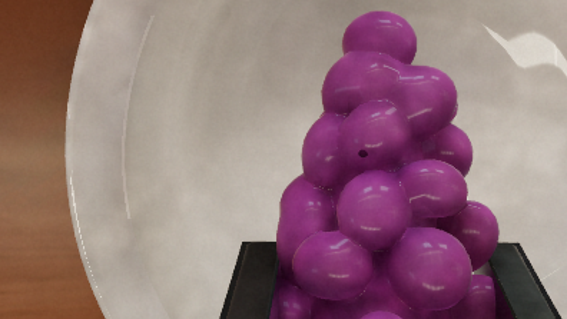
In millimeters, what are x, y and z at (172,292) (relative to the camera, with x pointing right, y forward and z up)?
(-30, 189, -36)

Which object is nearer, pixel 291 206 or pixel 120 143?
pixel 291 206

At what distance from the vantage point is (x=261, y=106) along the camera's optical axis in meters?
0.229

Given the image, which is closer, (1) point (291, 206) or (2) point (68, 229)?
(1) point (291, 206)

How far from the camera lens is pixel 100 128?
0.166m

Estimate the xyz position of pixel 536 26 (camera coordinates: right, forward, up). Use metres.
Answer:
(0.086, 0.230, 0.045)

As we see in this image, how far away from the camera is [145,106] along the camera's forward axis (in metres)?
0.175

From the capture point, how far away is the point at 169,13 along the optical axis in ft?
0.552

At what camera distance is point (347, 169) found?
0.355ft

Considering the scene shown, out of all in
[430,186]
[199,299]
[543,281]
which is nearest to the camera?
[430,186]

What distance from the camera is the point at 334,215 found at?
0.109 metres

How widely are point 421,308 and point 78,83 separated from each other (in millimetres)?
97

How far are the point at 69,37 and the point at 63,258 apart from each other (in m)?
0.077

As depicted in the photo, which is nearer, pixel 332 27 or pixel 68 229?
pixel 332 27

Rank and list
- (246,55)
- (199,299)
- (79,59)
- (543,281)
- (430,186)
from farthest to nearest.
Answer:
(543,281)
(246,55)
(199,299)
(79,59)
(430,186)

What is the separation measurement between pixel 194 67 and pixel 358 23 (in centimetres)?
9.7

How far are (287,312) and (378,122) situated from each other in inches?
1.34

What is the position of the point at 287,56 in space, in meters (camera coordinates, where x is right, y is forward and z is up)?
(0.001, 0.226, 0.033)

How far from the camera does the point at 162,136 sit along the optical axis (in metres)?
0.186

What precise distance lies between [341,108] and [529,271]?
1.58 inches

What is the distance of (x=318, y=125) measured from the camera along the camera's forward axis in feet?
0.358

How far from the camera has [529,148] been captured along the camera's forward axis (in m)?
0.245
